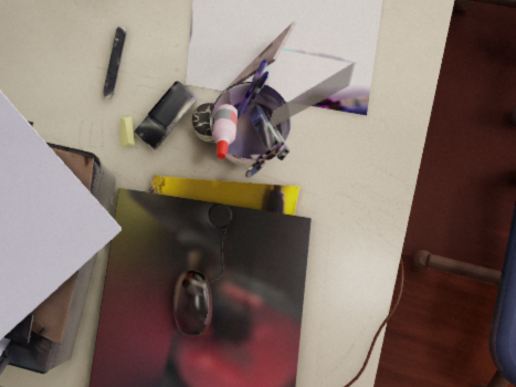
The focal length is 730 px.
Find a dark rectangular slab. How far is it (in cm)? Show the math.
Location: (255, 335)
Edges: (99, 317), (299, 347)
Apparent span = sqrt((299 - 99)^2 + (347 - 317)^2) = 202 px
Real span ≈ 29.9 cm
Depth = focal length * real span / apparent span = 730 * 29.9 / 202 = 108.1 cm
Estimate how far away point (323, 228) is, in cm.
112.7
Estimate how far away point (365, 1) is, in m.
1.185
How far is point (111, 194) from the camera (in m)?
1.146
